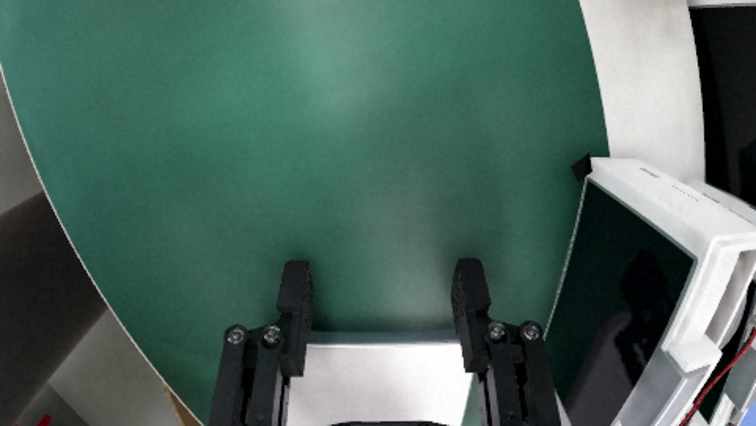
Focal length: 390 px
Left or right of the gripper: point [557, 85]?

Right

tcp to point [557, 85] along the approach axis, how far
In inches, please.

About 1.0in

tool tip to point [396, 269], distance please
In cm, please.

About 0.7cm

